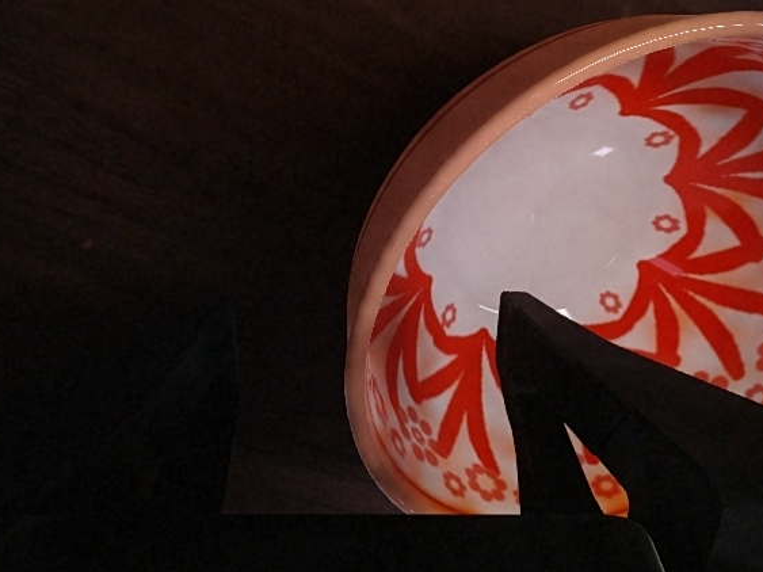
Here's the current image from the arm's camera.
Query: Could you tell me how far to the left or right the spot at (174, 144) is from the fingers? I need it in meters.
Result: left by 0.040
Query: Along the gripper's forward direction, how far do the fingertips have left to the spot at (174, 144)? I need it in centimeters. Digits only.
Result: 3.6
